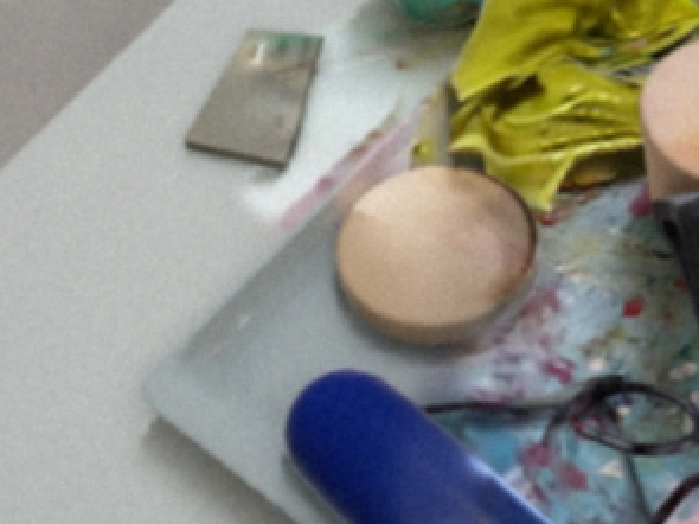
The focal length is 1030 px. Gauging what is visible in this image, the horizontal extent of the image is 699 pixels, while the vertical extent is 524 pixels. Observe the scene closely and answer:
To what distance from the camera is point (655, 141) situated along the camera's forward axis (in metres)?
0.490

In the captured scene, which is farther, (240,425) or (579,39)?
(579,39)

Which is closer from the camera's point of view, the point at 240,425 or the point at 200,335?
the point at 240,425

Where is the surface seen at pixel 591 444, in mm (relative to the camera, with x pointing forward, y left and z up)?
(491, -116, -88)

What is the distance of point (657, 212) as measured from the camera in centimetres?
50.3

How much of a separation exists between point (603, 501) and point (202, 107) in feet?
1.195

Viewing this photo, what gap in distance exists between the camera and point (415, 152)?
60.6 centimetres

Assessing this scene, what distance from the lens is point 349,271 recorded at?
1.801ft

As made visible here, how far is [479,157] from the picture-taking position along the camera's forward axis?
608mm

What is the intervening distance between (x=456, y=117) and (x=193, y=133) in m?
0.178

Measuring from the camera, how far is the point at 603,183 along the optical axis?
1.923ft

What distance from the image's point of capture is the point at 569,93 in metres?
0.592

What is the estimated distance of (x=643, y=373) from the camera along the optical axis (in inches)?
20.09

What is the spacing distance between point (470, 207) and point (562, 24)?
5.29 inches

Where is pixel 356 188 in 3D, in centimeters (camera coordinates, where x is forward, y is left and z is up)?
(58.6, -0.4, 4.2)

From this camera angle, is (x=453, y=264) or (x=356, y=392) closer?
(x=356, y=392)

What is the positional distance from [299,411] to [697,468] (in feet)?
0.610
